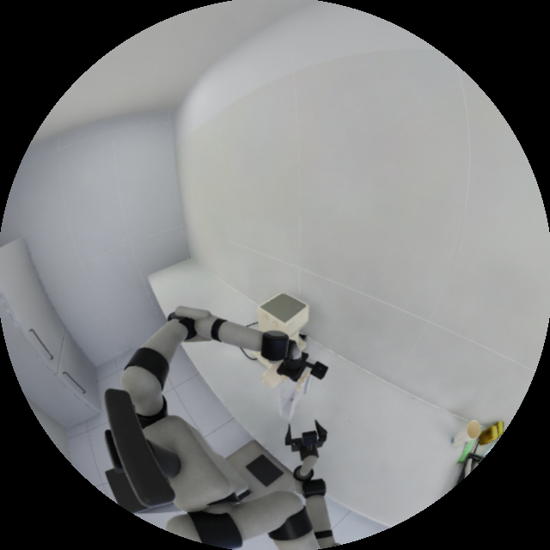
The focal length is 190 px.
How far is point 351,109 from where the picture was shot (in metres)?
0.42

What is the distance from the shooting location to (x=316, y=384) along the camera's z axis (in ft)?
2.51

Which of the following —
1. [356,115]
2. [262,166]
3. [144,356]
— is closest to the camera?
[144,356]

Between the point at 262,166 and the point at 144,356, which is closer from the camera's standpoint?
the point at 144,356

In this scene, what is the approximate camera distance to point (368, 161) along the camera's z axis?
473 millimetres

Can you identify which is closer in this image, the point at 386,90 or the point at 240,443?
the point at 386,90

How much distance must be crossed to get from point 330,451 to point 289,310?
0.62 meters

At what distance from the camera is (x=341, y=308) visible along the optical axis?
2.571 ft

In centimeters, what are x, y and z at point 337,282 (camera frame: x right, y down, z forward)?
(25.4, 3.0, 75.3)

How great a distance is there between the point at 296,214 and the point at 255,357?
71.4cm

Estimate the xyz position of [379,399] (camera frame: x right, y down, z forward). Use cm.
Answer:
(46.6, 55.4, 64.1)

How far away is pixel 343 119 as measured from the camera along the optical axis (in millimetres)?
456

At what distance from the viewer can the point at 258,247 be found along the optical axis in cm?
106.4

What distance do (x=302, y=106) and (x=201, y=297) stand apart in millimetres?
1389

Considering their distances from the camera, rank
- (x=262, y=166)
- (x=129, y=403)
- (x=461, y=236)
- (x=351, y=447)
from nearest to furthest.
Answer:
(x=129, y=403) < (x=461, y=236) < (x=351, y=447) < (x=262, y=166)

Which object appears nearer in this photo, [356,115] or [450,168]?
[450,168]

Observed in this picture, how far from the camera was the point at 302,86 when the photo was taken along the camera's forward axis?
472 mm

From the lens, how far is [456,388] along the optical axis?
42.7cm

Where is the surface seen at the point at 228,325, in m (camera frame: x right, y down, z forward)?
(-0.121, 0.130, 0.473)

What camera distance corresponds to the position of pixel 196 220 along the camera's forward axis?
5.286 ft

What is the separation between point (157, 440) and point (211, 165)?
1391 mm

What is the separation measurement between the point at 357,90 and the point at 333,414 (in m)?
1.19

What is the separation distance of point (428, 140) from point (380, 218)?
0.30m
